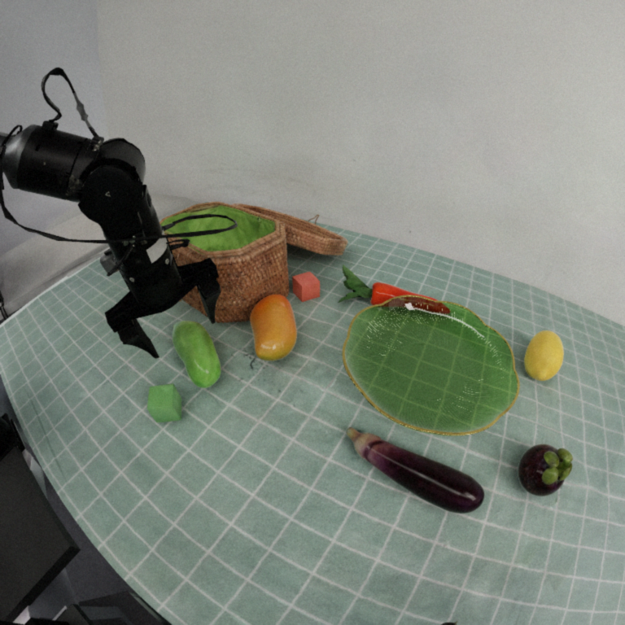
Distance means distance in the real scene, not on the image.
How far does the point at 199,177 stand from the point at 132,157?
2.710ft

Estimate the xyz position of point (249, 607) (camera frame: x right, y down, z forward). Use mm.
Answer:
(-57, 266, 186)

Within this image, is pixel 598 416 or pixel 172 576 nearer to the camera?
pixel 172 576

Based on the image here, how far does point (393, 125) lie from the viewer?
0.562 meters

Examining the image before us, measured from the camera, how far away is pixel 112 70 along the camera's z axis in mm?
813

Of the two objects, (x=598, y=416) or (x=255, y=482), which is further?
(x=598, y=416)

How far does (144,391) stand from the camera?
37.8 centimetres

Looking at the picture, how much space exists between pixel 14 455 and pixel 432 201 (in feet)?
2.917

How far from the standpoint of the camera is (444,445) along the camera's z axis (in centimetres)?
31.7

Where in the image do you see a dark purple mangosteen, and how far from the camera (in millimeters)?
(544, 481), 224 millimeters

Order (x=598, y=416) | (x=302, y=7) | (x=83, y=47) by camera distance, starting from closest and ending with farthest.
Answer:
(x=598, y=416), (x=302, y=7), (x=83, y=47)

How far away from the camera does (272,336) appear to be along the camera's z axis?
1.301ft

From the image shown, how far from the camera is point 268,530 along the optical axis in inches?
9.83

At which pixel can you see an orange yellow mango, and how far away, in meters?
(266, 326), 0.406 meters

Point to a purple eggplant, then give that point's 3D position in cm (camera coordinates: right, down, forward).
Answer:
[466,490], at (14.6, 16.8, 23.4)

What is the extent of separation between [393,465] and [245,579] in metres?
0.185

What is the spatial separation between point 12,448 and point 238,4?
1048mm

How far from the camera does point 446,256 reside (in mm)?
675

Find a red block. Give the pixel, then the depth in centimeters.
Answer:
[308, 290], 51.9 centimeters

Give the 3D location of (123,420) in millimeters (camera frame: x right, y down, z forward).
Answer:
(-248, 141, 338)

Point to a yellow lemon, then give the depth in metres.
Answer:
(537,359), 0.359 metres

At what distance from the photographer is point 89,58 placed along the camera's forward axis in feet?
2.498

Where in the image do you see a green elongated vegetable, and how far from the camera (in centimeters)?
(193,339), 38.9 centimeters
